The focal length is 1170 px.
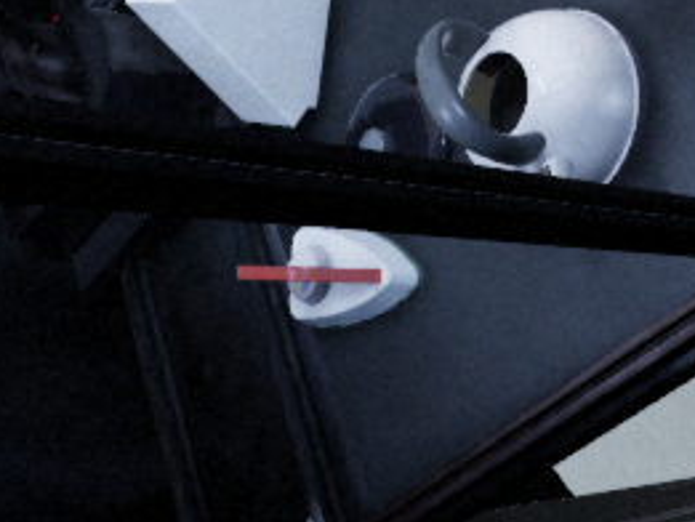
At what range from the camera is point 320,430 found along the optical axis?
0.894 meters

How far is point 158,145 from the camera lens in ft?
1.112

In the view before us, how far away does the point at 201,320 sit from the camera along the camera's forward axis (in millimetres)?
1036

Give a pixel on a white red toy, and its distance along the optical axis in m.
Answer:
[334, 294], 0.852 m

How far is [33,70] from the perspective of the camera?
0.958 meters

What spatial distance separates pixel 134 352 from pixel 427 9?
48.0cm

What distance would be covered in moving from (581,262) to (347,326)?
0.229m

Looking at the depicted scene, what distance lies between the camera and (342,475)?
87.8 centimetres

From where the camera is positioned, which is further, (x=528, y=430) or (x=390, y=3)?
(x=390, y=3)

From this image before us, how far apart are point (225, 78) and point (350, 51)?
9.5cm

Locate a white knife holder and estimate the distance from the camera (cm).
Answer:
[235,51], 86.4 cm

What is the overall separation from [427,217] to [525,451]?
36.2 centimetres

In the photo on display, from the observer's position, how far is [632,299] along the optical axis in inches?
26.58

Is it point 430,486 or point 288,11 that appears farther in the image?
point 288,11

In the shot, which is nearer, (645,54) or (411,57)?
(645,54)

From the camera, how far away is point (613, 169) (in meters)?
0.670

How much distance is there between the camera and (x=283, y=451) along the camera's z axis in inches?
36.84

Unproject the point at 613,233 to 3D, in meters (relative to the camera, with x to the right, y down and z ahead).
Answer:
(0.108, -0.011, 0.470)

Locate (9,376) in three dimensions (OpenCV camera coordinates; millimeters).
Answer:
(-274, 95, 1032)

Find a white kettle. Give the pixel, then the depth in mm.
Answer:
[533,97], 650 mm
